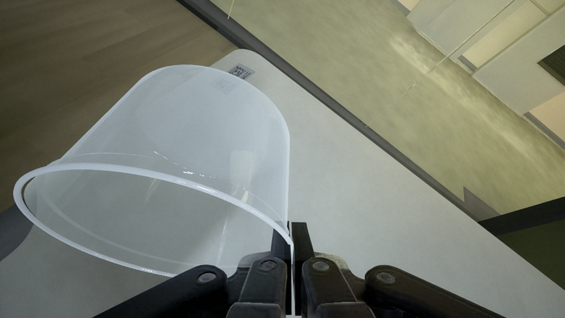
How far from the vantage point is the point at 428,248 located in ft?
1.167

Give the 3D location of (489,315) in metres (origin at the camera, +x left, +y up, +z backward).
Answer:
(-0.048, -0.037, -0.058)

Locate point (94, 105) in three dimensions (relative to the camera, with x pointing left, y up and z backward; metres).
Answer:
(0.747, 0.211, -0.983)

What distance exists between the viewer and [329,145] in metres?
0.373

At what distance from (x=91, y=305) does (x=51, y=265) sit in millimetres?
41

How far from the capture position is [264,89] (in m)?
0.371

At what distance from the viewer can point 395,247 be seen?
0.329 metres

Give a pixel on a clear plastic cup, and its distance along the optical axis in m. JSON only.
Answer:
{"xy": [191, 142], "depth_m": 0.087}

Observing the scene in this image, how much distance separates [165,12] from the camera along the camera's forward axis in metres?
1.443

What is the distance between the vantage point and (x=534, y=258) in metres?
1.302

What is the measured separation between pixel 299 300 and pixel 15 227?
220 millimetres

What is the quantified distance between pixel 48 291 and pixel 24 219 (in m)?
0.058

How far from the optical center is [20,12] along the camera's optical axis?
1.043m

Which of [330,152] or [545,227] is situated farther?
[545,227]

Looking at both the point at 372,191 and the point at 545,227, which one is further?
the point at 545,227

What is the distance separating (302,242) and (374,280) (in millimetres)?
35

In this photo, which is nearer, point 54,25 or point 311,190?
point 311,190

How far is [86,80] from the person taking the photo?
102.2cm
